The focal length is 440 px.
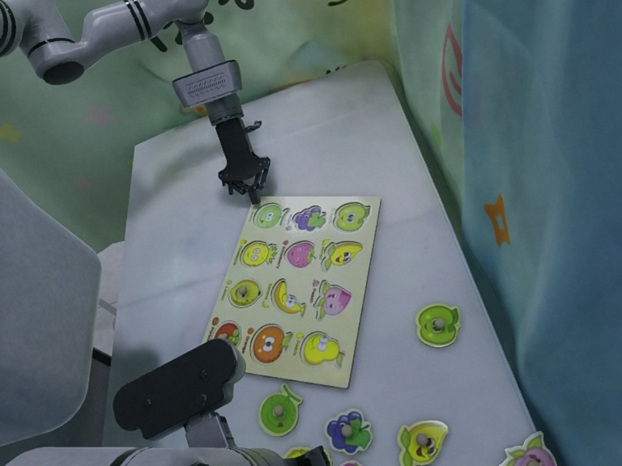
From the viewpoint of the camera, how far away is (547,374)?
389 mm

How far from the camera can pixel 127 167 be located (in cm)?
102.0

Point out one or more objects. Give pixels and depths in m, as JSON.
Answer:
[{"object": "fruit puzzle board", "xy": [277, 239], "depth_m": 0.702}]

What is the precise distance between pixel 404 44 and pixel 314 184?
260 millimetres

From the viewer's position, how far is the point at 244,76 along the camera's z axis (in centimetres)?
87.5

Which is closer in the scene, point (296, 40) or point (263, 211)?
point (263, 211)

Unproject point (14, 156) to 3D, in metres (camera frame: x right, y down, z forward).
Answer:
(-0.646, -0.167, 0.963)

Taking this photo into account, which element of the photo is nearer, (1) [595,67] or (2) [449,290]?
(1) [595,67]

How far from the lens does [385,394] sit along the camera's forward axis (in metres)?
0.531

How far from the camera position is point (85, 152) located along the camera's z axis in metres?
0.970

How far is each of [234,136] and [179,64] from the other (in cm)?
22.9

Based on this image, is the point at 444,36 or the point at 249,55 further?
the point at 249,55

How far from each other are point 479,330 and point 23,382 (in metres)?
0.475

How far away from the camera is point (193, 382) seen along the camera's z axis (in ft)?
1.049

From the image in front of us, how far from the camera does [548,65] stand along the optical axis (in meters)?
0.270

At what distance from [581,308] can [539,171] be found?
11.0cm

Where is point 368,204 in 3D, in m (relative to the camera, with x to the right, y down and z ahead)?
(0.089, -0.045, 0.690)

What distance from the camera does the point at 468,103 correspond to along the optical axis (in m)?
0.459
